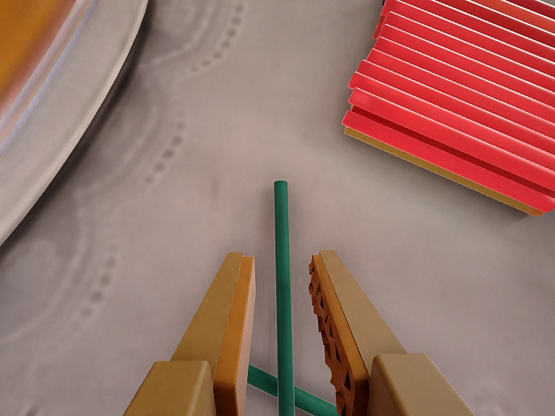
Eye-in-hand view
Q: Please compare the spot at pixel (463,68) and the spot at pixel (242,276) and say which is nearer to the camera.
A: the spot at pixel (242,276)
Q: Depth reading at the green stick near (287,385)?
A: 2.7 in
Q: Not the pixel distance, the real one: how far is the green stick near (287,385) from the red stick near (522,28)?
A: 5.5 in
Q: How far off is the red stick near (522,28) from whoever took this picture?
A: 3.1 in
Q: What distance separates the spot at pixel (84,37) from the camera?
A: 2.7 in
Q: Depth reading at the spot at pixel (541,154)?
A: 2.9 in
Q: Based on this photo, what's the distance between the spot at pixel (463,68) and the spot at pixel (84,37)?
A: 4.7 in
